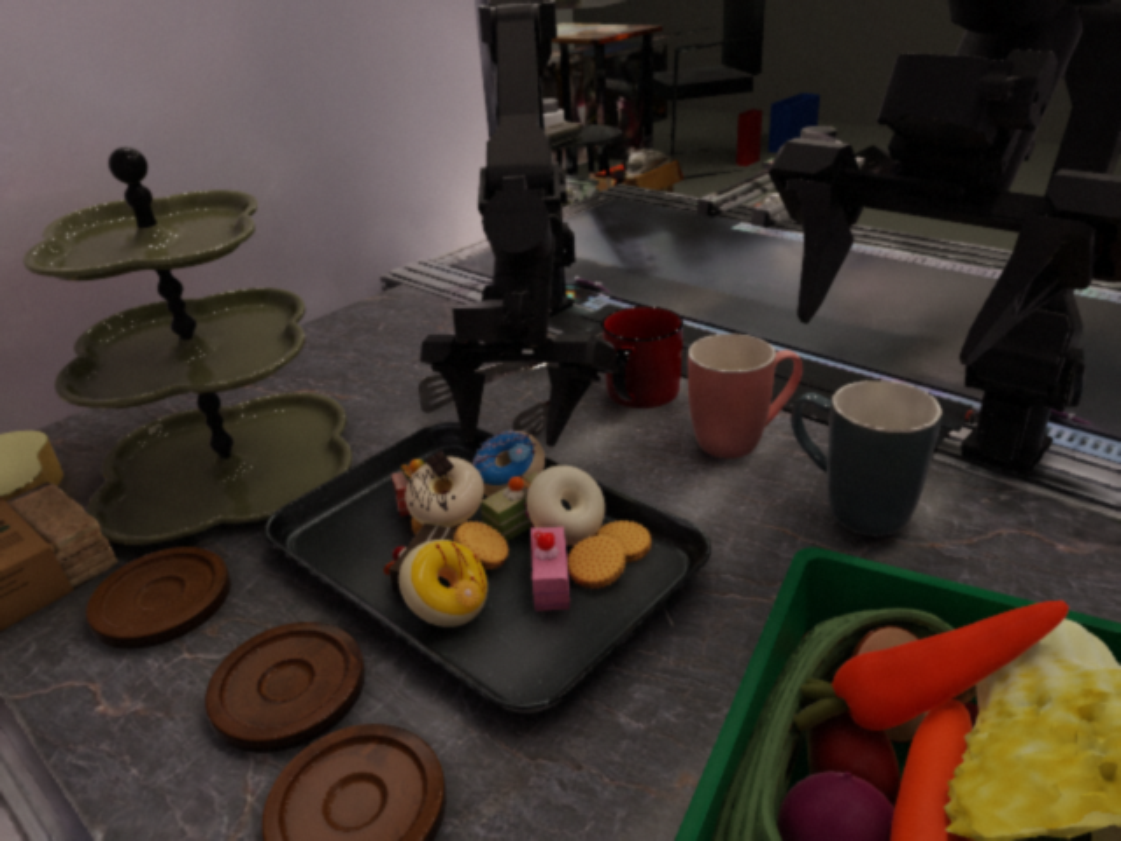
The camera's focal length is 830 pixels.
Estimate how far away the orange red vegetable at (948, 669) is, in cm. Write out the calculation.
Actual size ≈ 13.6 cm
Endpoints: (797, 713), (1035, 644)
Apparent size = √((1035 - 797)² + (713 - 644)²) = 248 px
Depth = focal length × actual size / apparent size = 830 × 13.6 / 248 = 45.5 cm
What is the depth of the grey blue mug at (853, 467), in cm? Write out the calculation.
Actual size ≈ 12.4 cm
Endpoints: (840, 522), (875, 380)
Apparent size = √((875 - 840)² + (522 - 380)²) = 146 px
Depth = focal length × actual size / apparent size = 830 × 12.4 / 146 = 70.5 cm
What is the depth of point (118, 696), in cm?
61.0
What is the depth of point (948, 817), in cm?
39.0
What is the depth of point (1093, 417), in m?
0.84
